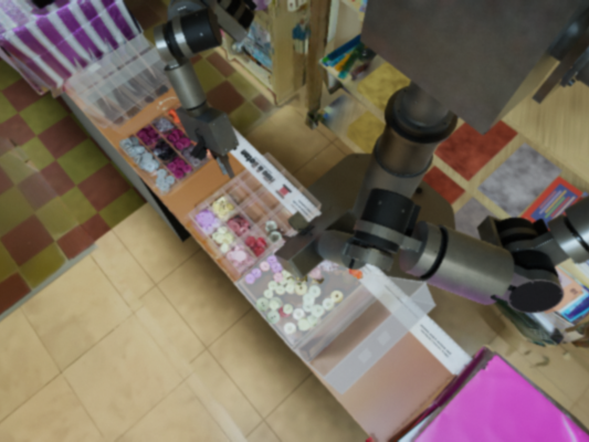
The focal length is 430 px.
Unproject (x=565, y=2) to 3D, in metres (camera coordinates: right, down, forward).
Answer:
(0.340, -0.275, 0.558)

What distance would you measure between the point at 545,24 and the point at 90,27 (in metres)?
0.982

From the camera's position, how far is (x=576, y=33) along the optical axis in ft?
2.012

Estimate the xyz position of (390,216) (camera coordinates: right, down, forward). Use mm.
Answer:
(130, -7, 591)

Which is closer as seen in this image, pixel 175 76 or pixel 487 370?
pixel 175 76

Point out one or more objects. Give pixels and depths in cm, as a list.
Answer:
- clear organizer tray [267, 187]: 101.9 cm
- clear plastic container [365, 328]: 84.9 cm

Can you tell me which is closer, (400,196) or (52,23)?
(400,196)

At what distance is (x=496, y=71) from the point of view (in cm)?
69.8

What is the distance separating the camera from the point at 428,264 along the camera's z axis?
1.958ft

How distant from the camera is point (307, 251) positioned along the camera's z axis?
2.417 ft

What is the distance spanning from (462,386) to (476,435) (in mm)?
94

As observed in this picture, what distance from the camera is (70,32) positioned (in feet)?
3.356

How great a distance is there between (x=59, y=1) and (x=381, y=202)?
3.006 feet

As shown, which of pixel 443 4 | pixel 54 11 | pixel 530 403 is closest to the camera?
pixel 443 4

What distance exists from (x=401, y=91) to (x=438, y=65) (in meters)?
0.238

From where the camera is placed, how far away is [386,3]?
0.778 meters

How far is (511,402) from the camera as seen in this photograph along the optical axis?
816 millimetres

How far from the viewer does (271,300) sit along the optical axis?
917 mm
